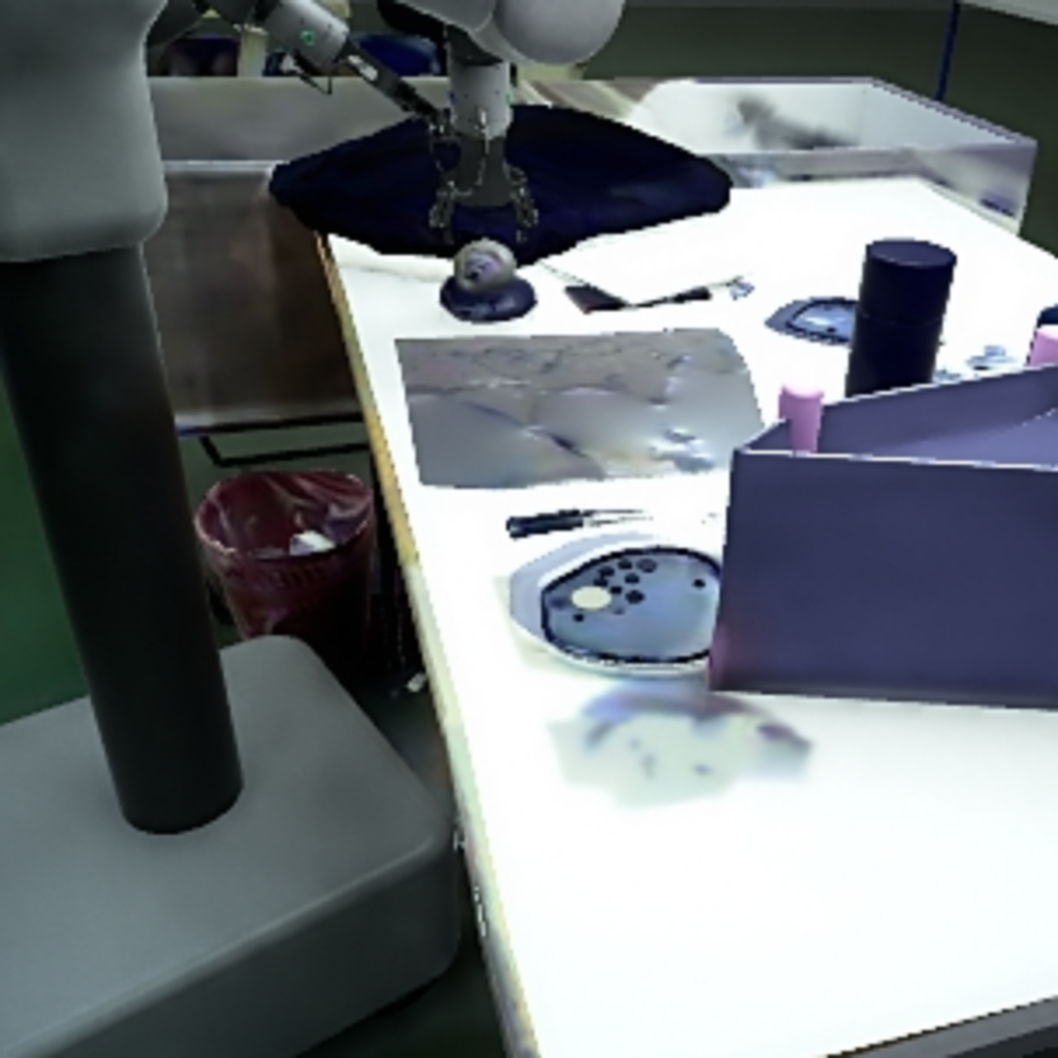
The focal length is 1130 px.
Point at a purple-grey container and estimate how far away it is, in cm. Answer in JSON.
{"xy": [923, 549], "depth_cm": 65.9}
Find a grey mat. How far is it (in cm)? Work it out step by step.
Pixel: (508, 438)
Opposite edges: (408, 416), (757, 402)
Apparent size = √((757 - 408)² + (416 - 402)²) = 349 px
Real size ≈ 33.3 cm
Depth = focal length × real size / apparent size = 1130 × 33.3 / 349 = 107.8 cm
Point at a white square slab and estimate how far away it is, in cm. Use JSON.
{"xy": [616, 277], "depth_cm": 135.2}
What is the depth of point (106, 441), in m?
0.962
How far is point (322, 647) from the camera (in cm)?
178.2
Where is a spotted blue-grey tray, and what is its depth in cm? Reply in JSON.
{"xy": [668, 637], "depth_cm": 76.4}
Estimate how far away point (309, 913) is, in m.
1.128
